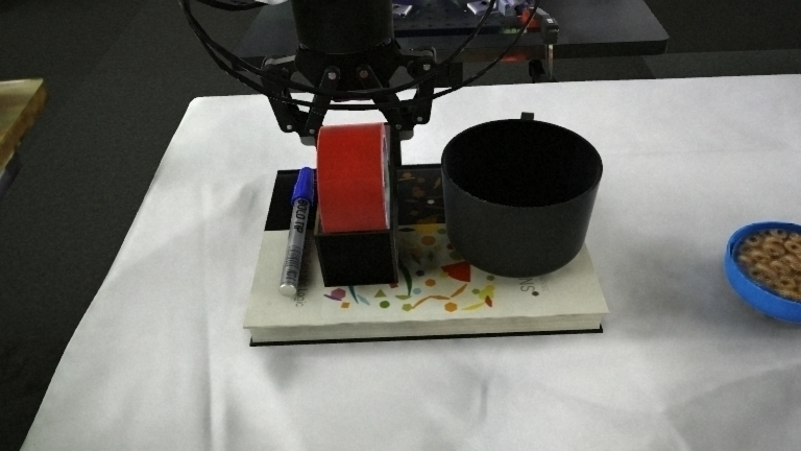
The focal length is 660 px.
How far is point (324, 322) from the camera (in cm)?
51.2
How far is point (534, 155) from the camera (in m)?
0.586
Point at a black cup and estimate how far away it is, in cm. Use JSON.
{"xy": [517, 171], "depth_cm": 60.0}
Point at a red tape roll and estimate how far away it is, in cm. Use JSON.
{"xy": [366, 172], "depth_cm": 48.6}
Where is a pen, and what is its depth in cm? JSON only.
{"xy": [290, 268], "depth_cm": 53.9}
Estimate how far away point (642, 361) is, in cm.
50.4
